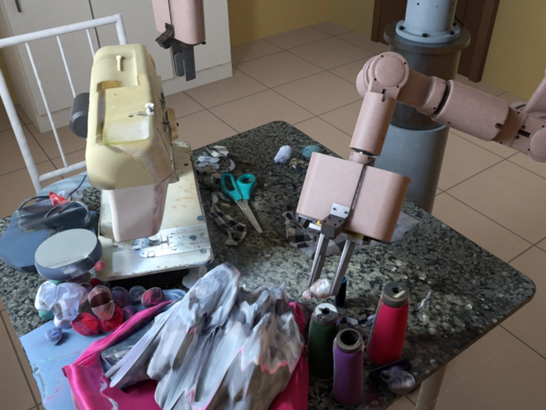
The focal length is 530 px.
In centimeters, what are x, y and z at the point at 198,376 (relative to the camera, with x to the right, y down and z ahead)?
(-8.8, 20.0, 62.3)

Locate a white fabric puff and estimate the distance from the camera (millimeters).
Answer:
(318, 290), 779 millimeters

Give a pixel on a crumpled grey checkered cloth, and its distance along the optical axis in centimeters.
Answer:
(233, 368), 61.9 centimeters

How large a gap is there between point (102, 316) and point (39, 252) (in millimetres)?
141

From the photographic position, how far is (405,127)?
123.1 centimetres

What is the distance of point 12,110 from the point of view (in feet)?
4.57

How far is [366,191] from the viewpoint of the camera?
2.463 feet

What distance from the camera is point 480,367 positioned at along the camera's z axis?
1.65 meters

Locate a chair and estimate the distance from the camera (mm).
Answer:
(39, 180), 1511 mm

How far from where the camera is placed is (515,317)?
5.930ft

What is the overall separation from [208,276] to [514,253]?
170.6cm

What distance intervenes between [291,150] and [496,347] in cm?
103.0

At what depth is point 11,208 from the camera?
2.34 metres

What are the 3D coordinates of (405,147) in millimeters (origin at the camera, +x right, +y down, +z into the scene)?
(311, -134, 1252)

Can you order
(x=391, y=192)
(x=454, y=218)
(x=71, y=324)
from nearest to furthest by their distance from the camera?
(x=391, y=192), (x=71, y=324), (x=454, y=218)

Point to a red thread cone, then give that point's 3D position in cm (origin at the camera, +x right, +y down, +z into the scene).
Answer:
(380, 349), at (14.8, 19.8, 73.3)

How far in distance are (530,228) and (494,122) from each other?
1.58 m

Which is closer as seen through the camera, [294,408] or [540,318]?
[294,408]

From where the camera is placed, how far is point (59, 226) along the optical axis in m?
0.92

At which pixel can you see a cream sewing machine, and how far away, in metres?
(137,202), 0.756 metres

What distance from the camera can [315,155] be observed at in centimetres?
79.1

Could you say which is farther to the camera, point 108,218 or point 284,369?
point 108,218
